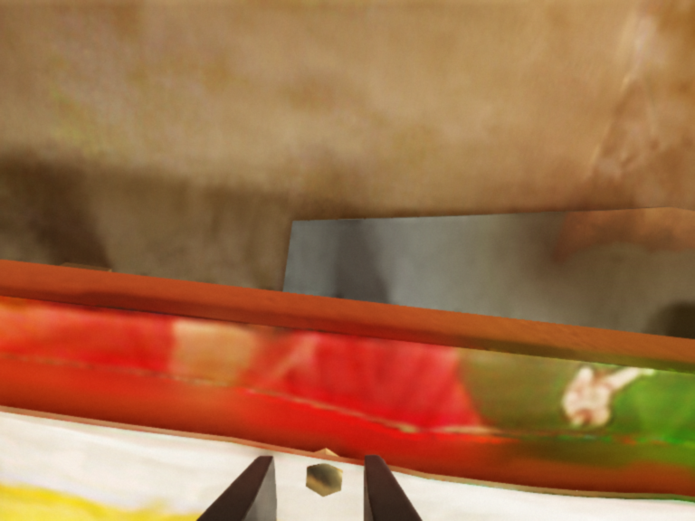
The direct distance between the point at column 390, row 508 and the small hexagonal nut at column 322, row 475 works out to 0.030m.
Looking at the point at column 592, row 315 and the small hexagonal nut at column 322, row 475, the camera sits closer to the small hexagonal nut at column 322, row 475.
From where the picture was taken, the point at column 390, row 508 is about 0.065m away.
